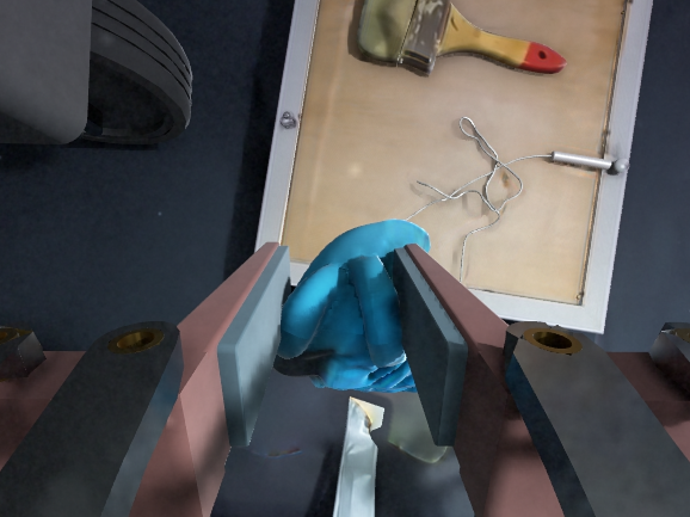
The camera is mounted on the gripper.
[request] Tell me which way, left or right, the TCP should go for the white cable.
[reply] right
[request] Tell me which way, left or right, the TCP should go for the paint brush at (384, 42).
[reply] right
[request] Robot self-check: advance 20 in in gripper direction; still short of the white cable? Answer yes or no.
[reply] no
